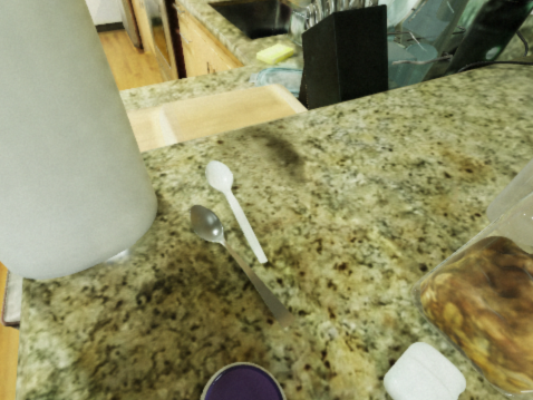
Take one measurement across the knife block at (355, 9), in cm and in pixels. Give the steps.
Physical size: about 16.6 cm
Edge pixels: (305, 11), (386, 9)
Size in pixels = sqrt((386 - 305)^2 + (11 - 9)^2) = 81 px
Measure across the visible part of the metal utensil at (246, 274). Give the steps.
Physical size: about 17.2 cm
Edge pixels: (191, 206), (288, 326)
Size in pixels = sqrt((288 - 191)^2 + (326 - 206)^2) = 154 px
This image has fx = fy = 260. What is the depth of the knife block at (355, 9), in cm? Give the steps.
Distance = focal length * physical size / size in pixels = 260 * 16.6 / 81 = 53.3 cm
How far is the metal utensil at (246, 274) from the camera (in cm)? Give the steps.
Distance = focal length * physical size / size in pixels = 260 * 17.2 / 154 = 29.0 cm
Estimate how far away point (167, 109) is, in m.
0.657
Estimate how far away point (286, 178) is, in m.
0.372
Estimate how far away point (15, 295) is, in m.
0.598
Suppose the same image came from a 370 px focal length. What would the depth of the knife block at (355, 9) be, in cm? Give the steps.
Distance = focal length * physical size / size in pixels = 370 * 16.6 / 81 = 75.8 cm
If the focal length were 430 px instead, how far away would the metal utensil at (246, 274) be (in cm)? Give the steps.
Distance = focal length * physical size / size in pixels = 430 * 17.2 / 154 = 48.0 cm
